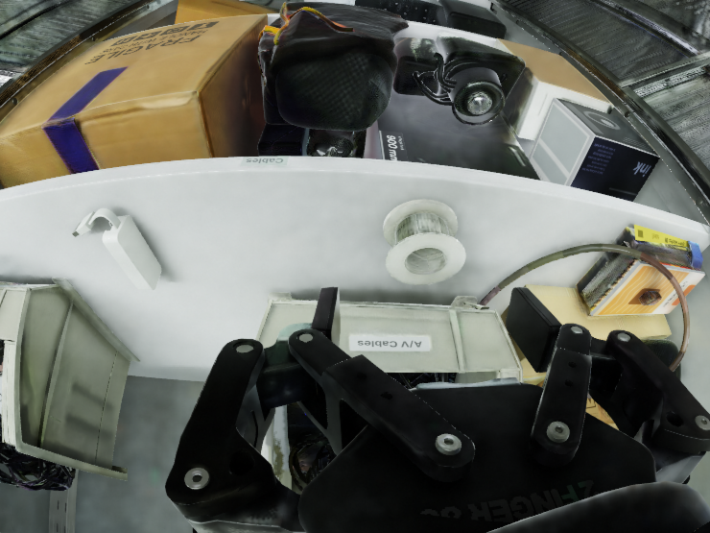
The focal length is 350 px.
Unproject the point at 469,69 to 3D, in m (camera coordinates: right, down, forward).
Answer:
(0.144, -0.263, 0.401)

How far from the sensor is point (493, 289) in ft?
1.03

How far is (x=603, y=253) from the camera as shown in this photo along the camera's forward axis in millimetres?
273

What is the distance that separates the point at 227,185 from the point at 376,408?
19.1 cm

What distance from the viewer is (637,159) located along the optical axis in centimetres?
33.0

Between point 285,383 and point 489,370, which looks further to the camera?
point 489,370

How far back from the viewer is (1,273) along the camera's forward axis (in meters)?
0.27

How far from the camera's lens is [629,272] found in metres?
0.23

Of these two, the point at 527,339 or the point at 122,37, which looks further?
the point at 122,37

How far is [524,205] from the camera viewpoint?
0.23m

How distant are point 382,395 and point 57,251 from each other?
0.34m

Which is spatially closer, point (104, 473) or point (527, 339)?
point (527, 339)

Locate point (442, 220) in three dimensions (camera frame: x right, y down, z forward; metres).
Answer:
(0.060, -0.032, 0.238)

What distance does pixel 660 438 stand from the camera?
0.06 meters

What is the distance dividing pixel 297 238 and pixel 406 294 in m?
0.12

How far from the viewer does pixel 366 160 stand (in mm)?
222

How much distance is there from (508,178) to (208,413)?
0.758 ft
